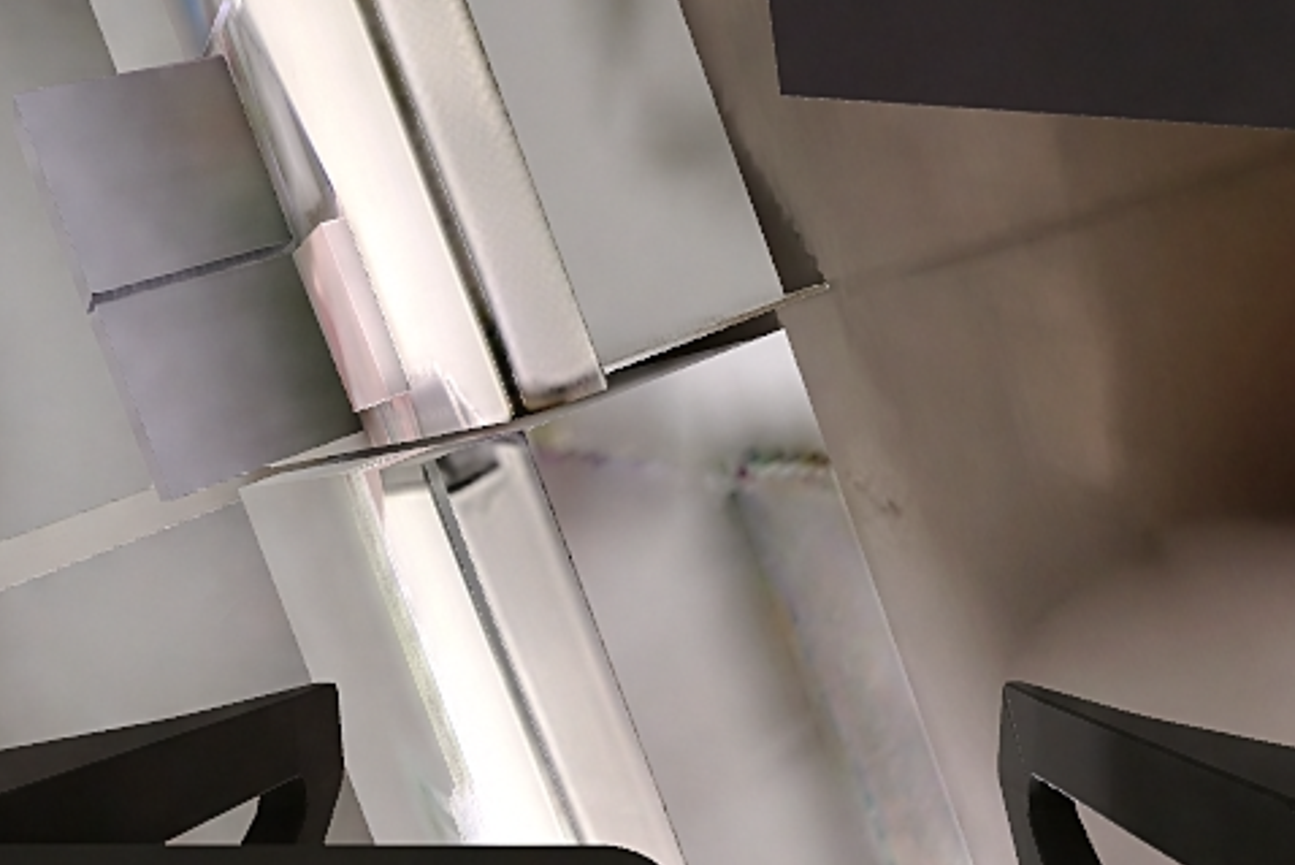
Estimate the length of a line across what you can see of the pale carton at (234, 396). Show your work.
Actual size ≈ 9.1 cm
Edge pixels: (190, 279), (261, 468)
Apparent size = √((261 - 190)² + (468 - 279)²) = 202 px
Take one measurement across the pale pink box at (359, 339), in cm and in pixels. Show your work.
Actual size ≈ 7.5 cm
Edge pixels: (316, 230), (384, 401)
Apparent size = √((384 - 316)² + (401 - 230)²) = 184 px
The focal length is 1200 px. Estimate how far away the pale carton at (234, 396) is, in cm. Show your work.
Distance from the camera = focal length · actual size / apparent size = 1200 · 9.1 / 202 = 54.1 cm
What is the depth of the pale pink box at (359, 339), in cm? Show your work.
Distance from the camera = focal length · actual size / apparent size = 1200 · 7.5 / 184 = 48.9 cm
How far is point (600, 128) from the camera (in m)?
0.483
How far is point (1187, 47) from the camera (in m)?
0.195
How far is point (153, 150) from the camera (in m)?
0.539
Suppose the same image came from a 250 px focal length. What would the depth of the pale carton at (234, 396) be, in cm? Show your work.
Distance from the camera = focal length · actual size / apparent size = 250 · 9.1 / 202 = 11.3 cm
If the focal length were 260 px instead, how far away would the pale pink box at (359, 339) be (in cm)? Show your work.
Distance from the camera = focal length · actual size / apparent size = 260 · 7.5 / 184 = 10.6 cm
